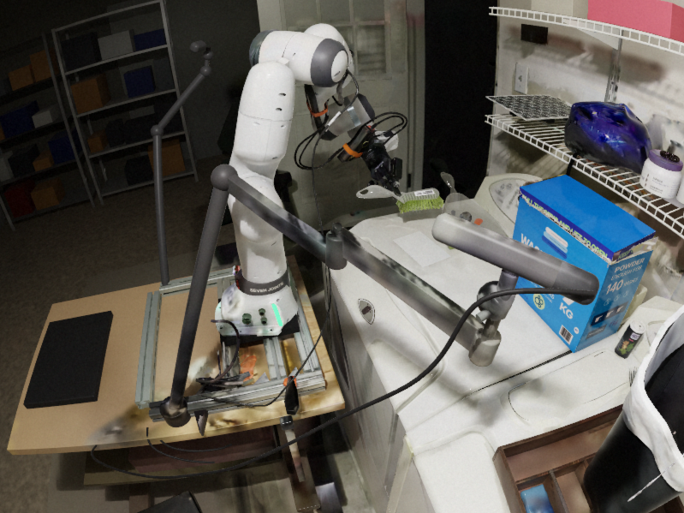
Comparing the surface at <343, 459> and the green brush at <432, 194>, the smaller distance from the camera belongs to the green brush at <432, 194>.
Comparing the surface at <487, 363> and the blue helmet at <631, 144>, the smaller distance from the camera belongs to the surface at <487, 363>.
Comparing the surface at <445, 261> and the surface at <518, 49>, the smaller distance from the camera belongs to the surface at <445, 261>.
Comparing the surface at <352, 491> and the surface at <393, 211>, the smaller distance from the camera belongs to the surface at <352, 491>.
